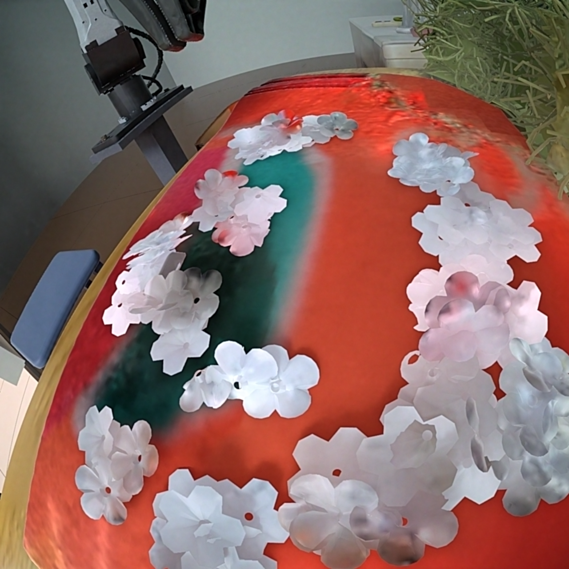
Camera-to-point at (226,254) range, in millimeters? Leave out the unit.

104

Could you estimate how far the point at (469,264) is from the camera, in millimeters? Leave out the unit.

70

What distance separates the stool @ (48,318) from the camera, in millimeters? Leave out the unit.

450

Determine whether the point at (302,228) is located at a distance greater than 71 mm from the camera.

Yes

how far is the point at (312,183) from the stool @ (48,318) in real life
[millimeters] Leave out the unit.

630

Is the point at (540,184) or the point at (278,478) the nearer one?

point at (278,478)

